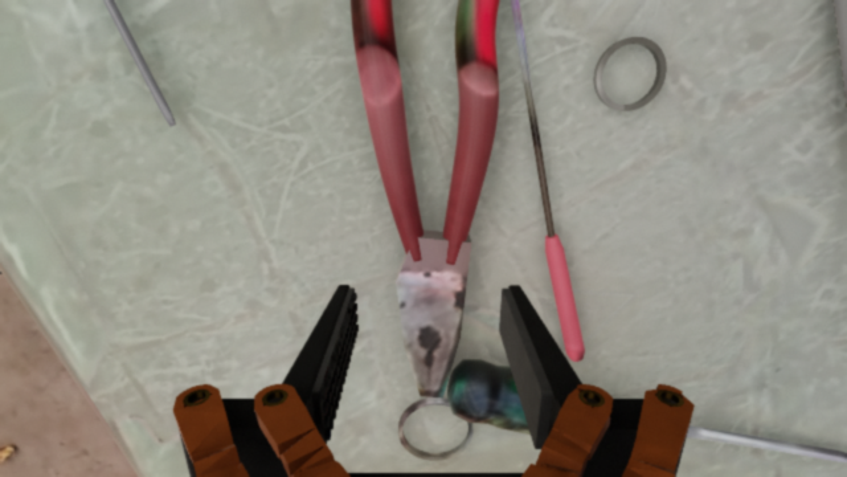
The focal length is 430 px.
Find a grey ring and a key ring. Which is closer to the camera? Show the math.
Grey ring: pixel (597, 82), depth ≈ 18.7 cm
Key ring: pixel (453, 453), depth ≈ 25.8 cm
Compare the depths: 18.7 < 25.8
Closer: grey ring
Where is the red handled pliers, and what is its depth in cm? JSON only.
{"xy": [433, 263], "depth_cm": 20.5}
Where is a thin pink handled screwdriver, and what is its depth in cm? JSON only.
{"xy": [556, 252], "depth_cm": 20.8}
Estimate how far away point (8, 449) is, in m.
1.15
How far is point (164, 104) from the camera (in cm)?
18.4
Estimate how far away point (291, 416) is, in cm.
9.9
